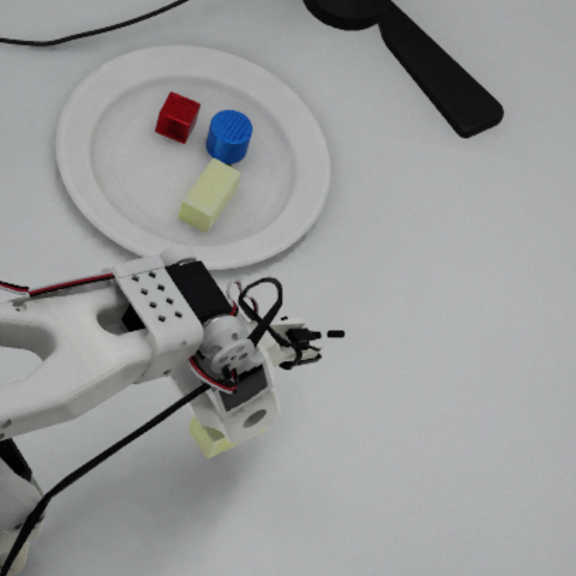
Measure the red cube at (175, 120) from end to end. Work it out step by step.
Actual size ≈ 2.8 cm
Edge pixels: (168, 138), (186, 97)
Size in the image = √((186 − 168)² + (138 − 97)²) = 45 px
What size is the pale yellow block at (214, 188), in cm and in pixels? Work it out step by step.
Actual size ≈ 4.4 cm
Edge pixels: (189, 224), (230, 166)
Size in the image = √((230 − 189)² + (224 − 166)²) = 71 px
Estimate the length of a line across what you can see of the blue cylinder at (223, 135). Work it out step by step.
Actual size ≈ 2.6 cm
Edge pixels: (209, 131), (249, 142)
Size in the image = √((249 − 209)² + (142 − 131)²) = 41 px
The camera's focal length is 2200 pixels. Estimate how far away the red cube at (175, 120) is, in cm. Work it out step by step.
Distance from the camera = focal length × actual size / size in the image = 2200 × 2.8 / 45 = 136.9 cm
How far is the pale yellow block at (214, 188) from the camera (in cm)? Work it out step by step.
Distance from the camera = focal length × actual size / size in the image = 2200 × 4.4 / 71 = 136.3 cm
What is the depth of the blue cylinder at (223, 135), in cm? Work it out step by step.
Distance from the camera = focal length × actual size / size in the image = 2200 × 2.6 / 41 = 139.5 cm
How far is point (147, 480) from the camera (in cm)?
123.4
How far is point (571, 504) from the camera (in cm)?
128.0
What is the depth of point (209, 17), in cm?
142.9
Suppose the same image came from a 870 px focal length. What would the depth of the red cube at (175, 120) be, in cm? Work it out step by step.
Distance from the camera = focal length × actual size / size in the image = 870 × 2.8 / 45 = 54.1 cm
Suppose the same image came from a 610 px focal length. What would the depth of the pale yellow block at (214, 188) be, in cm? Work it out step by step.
Distance from the camera = focal length × actual size / size in the image = 610 × 4.4 / 71 = 37.8 cm
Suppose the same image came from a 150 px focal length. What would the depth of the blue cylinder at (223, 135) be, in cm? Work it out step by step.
Distance from the camera = focal length × actual size / size in the image = 150 × 2.6 / 41 = 9.5 cm
